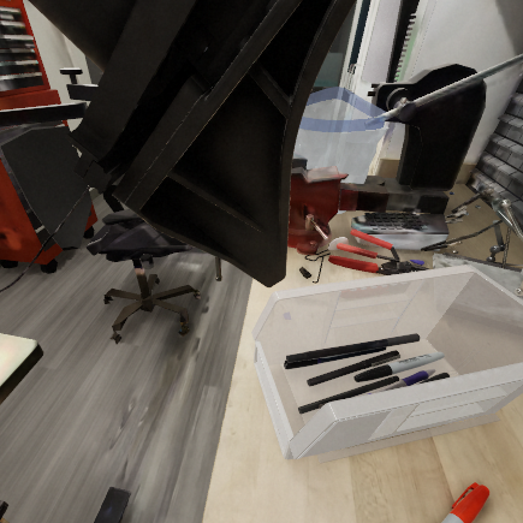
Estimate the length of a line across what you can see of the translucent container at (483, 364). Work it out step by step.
Real size ≈ 18.2 cm
Edges: (410, 273), (448, 432)
Size in pixels = √((448 - 410)² + (432 - 273)²) = 163 px
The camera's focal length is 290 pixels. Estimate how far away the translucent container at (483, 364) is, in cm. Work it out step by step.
Distance from the camera = focal length × real size / size in pixels = 290 × 18.2 / 163 = 32.4 cm
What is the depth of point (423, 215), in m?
0.640
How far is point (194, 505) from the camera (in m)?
1.029
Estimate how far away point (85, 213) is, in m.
1.428
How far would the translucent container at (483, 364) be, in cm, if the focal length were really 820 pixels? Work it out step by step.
Distance from the camera = focal length × real size / size in pixels = 820 × 18.2 / 163 = 91.6 cm
